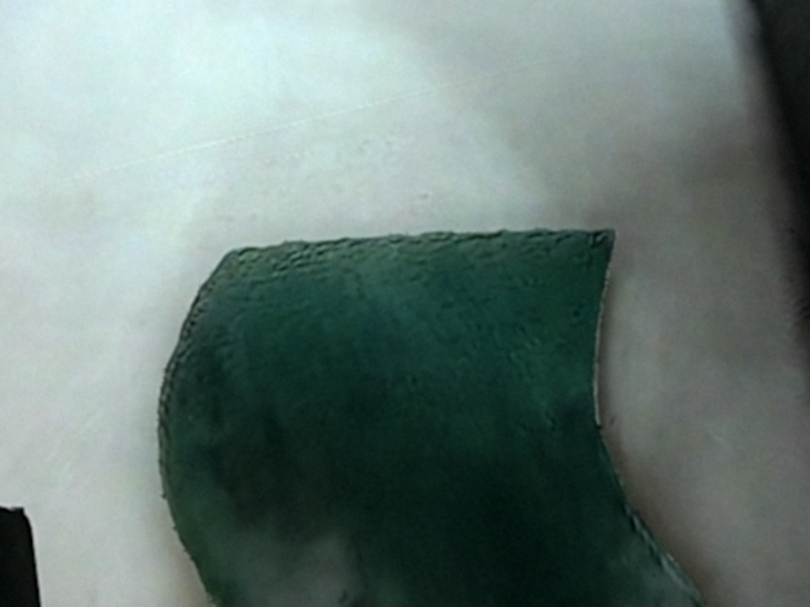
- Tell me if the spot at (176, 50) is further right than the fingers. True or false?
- false
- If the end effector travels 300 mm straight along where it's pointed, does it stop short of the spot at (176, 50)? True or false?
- false
